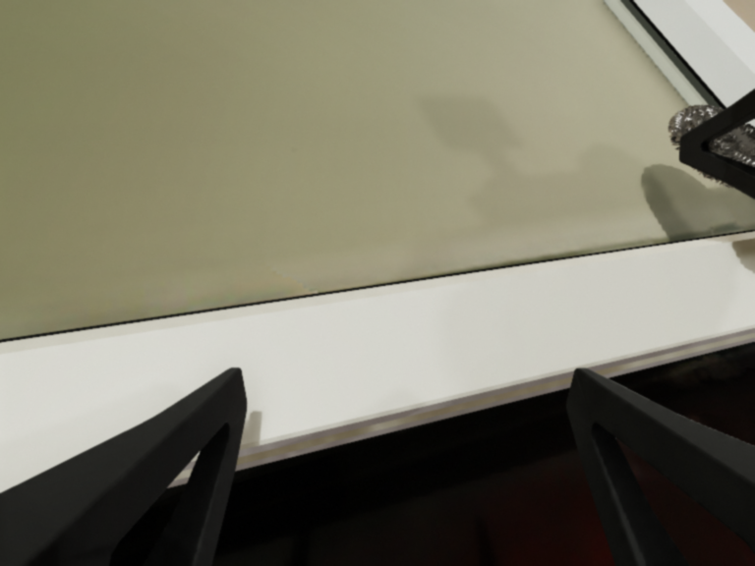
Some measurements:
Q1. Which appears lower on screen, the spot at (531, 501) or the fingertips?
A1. the spot at (531, 501)

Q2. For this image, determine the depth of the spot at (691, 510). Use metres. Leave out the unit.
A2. 0.308

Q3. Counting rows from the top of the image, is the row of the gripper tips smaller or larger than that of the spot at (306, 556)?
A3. smaller

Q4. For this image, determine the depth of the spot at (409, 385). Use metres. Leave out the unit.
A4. 0.161

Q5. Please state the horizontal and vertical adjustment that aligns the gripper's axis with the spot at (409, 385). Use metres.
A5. right 0.003; down 0.023

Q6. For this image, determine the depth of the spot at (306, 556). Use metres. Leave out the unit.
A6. 0.251

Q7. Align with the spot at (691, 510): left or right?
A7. right

